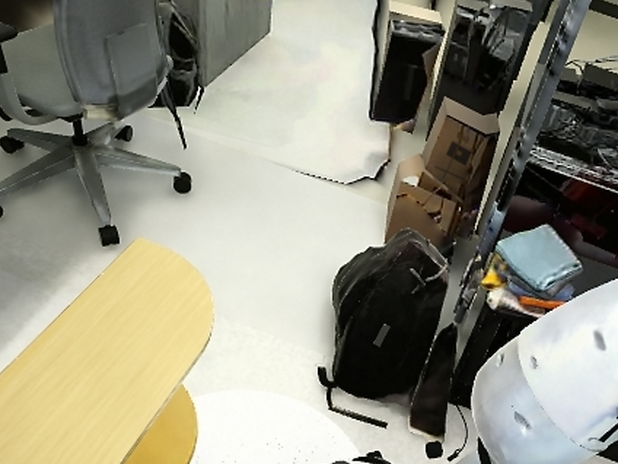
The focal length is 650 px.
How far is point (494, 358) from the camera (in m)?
0.517
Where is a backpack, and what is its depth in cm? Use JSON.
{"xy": [370, 323], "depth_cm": 181.5}
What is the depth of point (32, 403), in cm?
61.7
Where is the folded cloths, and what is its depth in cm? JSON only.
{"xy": [528, 266], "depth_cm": 165.4}
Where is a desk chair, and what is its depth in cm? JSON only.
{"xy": [105, 22], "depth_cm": 177.9}
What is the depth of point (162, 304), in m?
0.735
